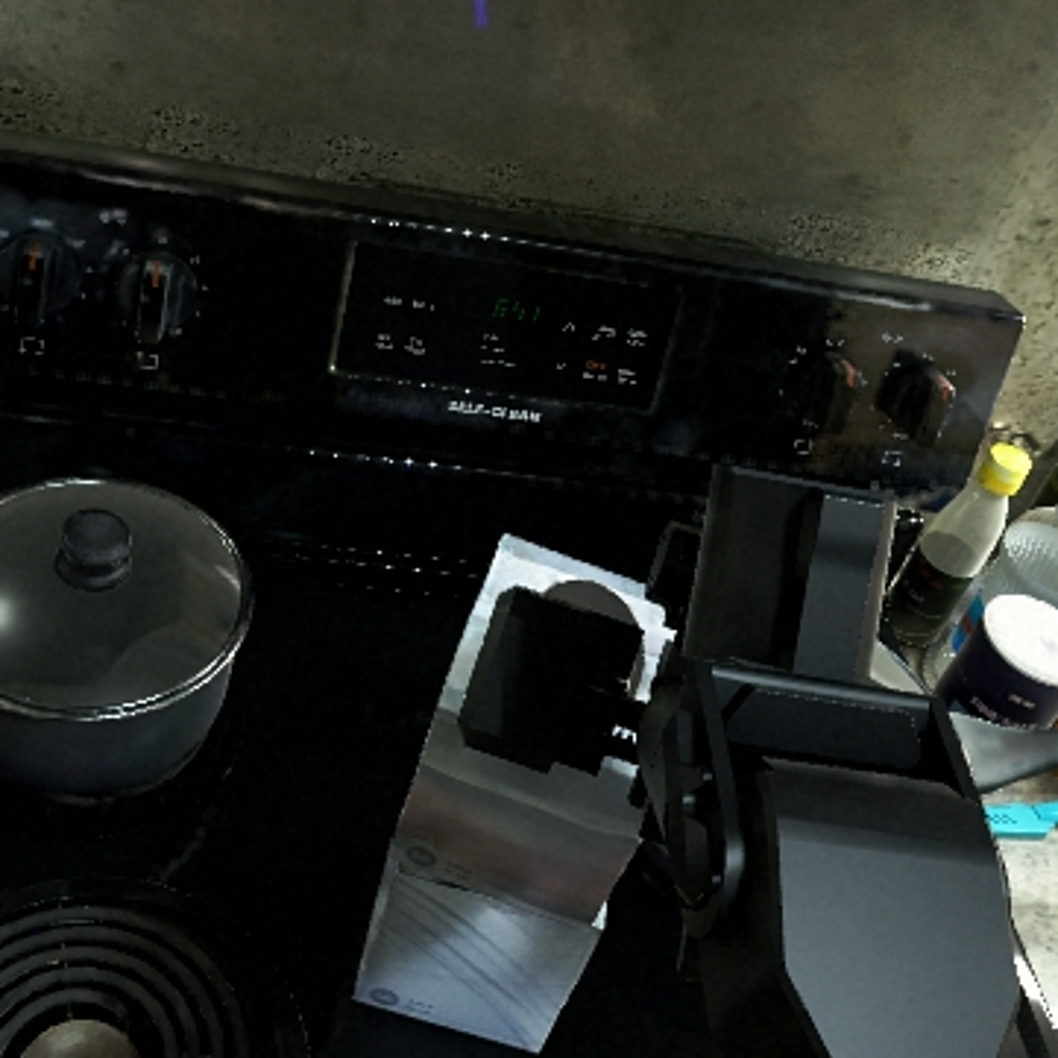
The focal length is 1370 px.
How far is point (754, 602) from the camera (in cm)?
39.9
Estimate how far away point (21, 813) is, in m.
0.806
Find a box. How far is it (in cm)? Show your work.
Position in the image: (511, 971)
Edge pixels: (369, 928), (576, 979)
Apparent size = √((576 − 369)² + (979 − 928)²) = 213 px
Real size ≈ 11.4 cm
Depth = focal length × real size / apparent size = 1370 × 11.4 / 213 = 73.3 cm
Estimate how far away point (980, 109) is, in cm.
100.5
